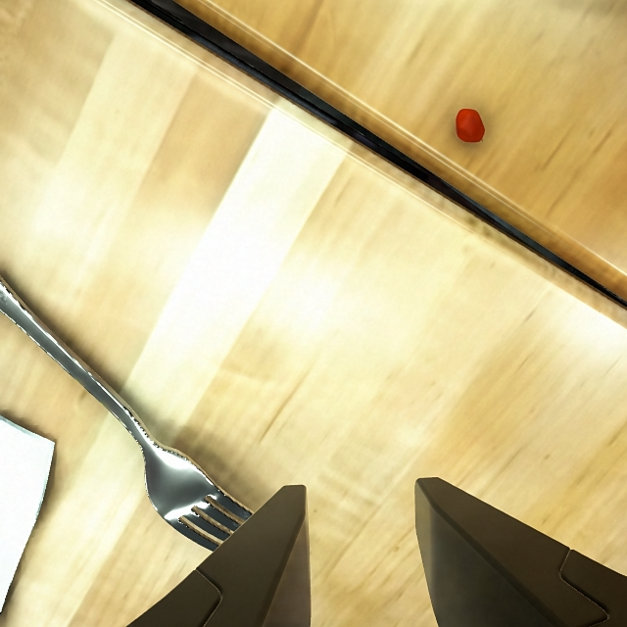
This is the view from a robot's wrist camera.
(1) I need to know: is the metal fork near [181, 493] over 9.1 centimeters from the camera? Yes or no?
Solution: yes
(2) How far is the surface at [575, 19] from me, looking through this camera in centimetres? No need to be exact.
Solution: 17 centimeters
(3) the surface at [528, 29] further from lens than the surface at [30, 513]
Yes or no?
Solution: no
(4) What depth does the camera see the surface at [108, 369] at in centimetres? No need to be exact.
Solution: 22 centimeters
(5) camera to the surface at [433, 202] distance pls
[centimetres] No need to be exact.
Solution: 19 centimeters
